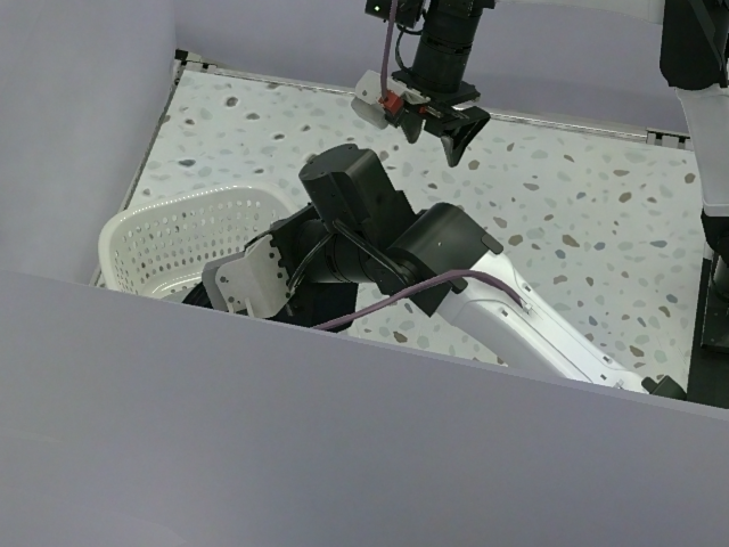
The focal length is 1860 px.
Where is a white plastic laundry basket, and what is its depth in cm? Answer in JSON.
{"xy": [183, 202], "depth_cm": 217.3}
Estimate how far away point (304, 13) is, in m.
2.410
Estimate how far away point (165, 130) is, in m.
2.393
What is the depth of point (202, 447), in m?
1.093
